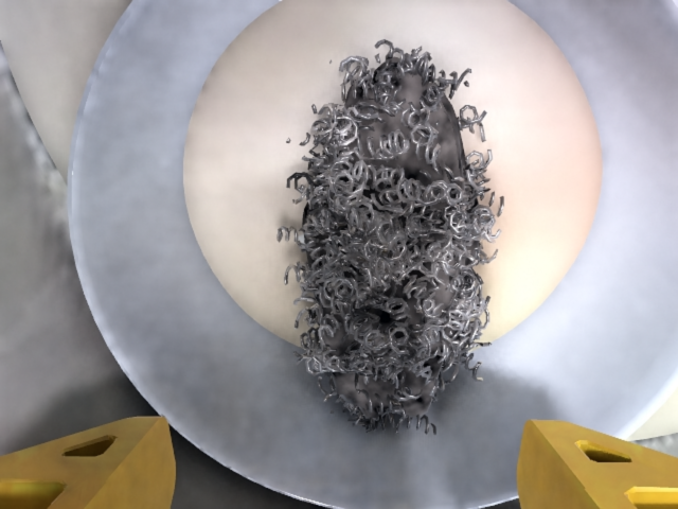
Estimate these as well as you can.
I need to know if the point at <654, 485> is closer than 4 centimeters to the camera.
Answer: No.
How far is the point at <338, 399> from where the picture was taken?
Answer: Approx. 17.3 centimeters.
Give the 3D distance separating the point at <654, 485> and the grey steel wool scrubber located at <392, 235>.
Answer: Approx. 8.3 centimeters.
Compute the norm of the vector from the point at <384, 173> to the point at <178, 456>.
Answer: Approx. 8.6 centimeters.
How far off is the point at <61, 312> from the point at <338, 399>?
Answer: Approx. 7.3 centimeters.
